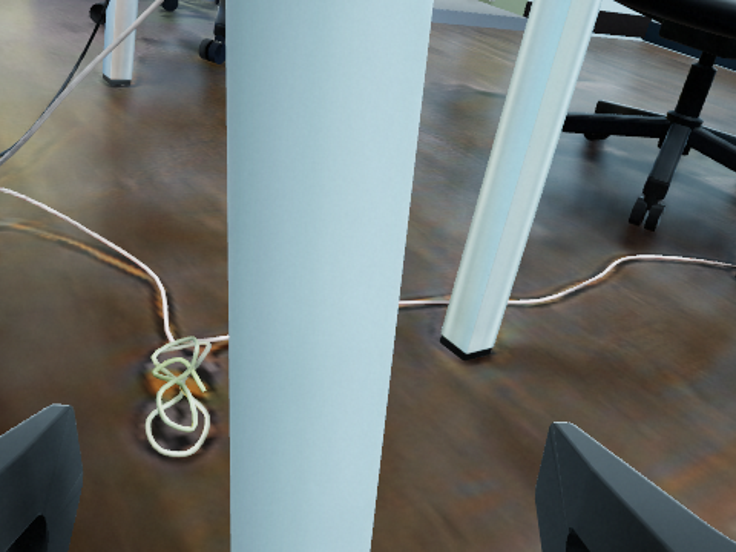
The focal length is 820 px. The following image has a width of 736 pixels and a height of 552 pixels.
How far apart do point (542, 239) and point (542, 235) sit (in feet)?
0.076

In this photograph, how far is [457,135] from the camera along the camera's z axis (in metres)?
1.981

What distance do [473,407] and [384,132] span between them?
2.949 ft

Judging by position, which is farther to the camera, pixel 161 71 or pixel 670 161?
pixel 161 71

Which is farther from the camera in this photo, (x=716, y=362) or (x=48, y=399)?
(x=716, y=362)

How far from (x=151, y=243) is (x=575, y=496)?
1.095 meters

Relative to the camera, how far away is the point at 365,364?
79 millimetres

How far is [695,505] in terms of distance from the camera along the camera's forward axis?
866 millimetres

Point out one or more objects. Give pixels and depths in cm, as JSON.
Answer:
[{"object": "cord", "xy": [170, 382], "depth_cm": 81.5}]

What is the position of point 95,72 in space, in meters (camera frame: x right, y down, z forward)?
(-0.614, -0.458, 1.841)

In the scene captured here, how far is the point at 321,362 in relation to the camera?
0.076 m

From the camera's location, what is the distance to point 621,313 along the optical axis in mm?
1257

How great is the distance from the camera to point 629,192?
1.843 metres

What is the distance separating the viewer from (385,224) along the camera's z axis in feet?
0.235

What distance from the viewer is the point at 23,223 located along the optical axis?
1118mm

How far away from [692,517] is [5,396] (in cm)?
80.6

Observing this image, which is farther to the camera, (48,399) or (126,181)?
(126,181)

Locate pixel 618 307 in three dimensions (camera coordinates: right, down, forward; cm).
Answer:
(38.3, 4.8, 127.5)
